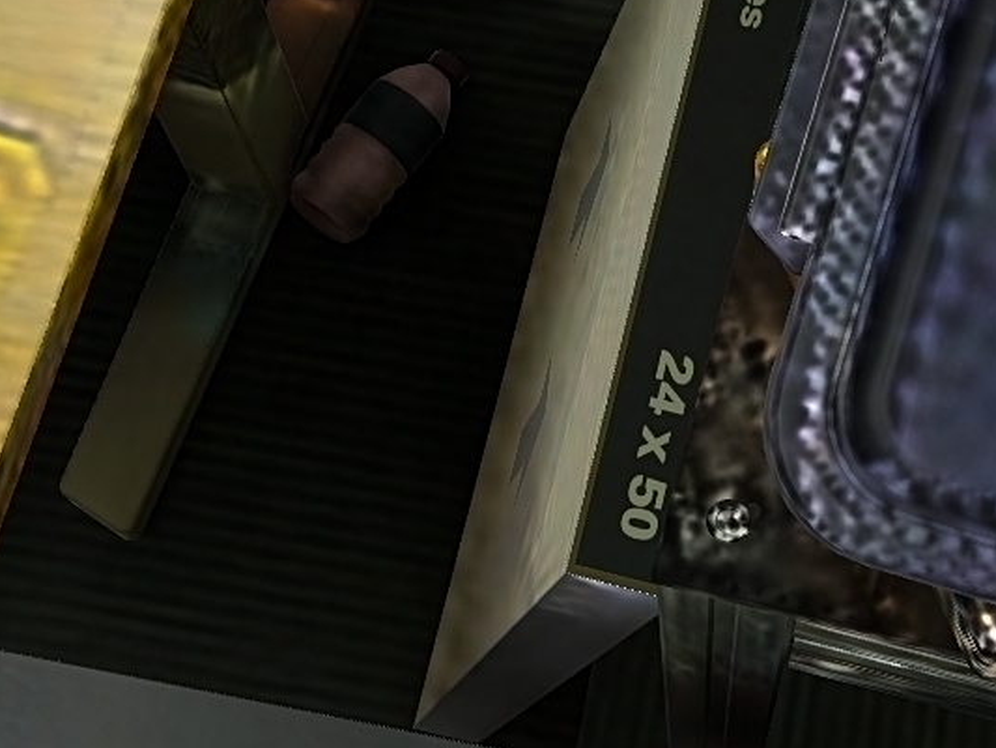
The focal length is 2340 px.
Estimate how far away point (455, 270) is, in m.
1.582
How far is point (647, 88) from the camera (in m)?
1.075
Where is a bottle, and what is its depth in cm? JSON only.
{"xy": [337, 182], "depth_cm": 154.4}
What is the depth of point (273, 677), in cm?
150.2
